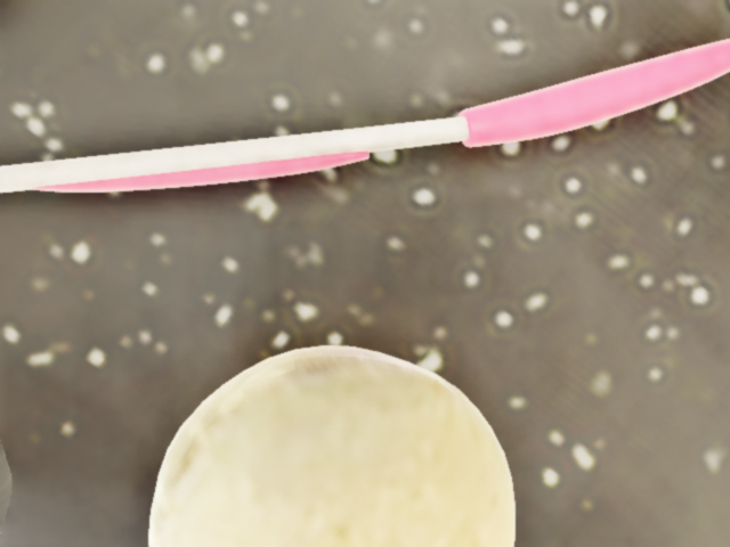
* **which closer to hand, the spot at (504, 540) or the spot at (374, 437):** spot at (374, 437)
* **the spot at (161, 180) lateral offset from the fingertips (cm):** left 6.2
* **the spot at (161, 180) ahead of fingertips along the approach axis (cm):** 11.1
